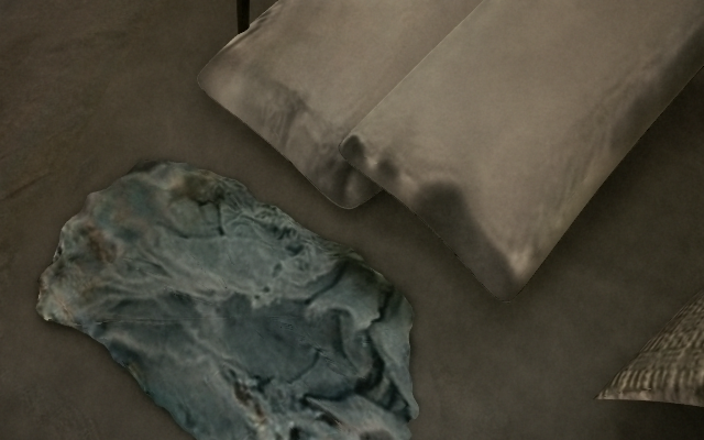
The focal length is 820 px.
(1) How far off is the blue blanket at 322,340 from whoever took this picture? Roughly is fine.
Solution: 4 ft
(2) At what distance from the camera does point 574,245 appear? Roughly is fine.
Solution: 4 ft
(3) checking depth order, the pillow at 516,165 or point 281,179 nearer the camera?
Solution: the pillow at 516,165
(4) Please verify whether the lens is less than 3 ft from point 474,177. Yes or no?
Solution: no
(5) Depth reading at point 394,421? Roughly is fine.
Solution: 4 ft
